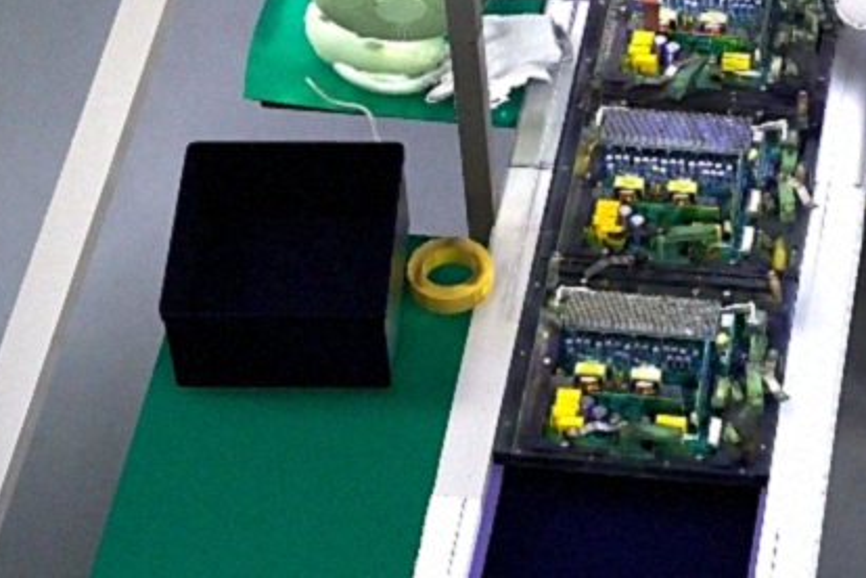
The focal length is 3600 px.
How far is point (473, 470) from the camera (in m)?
4.02
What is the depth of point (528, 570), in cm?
402.0
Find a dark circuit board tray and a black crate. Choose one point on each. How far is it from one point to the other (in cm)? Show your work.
Dark circuit board tray: pixel (812, 11), depth ≈ 444.4 cm
Black crate: pixel (249, 285), depth ≈ 422.5 cm
Gap in the image plane ≈ 75.3 cm
Depth gap = 444.4 - 422.5 = 21.9 cm
Total distance = √(gap in the image plane² + depth gap²) = √(75.3² + 21.9²) = 78.4 cm
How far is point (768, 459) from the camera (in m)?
4.01
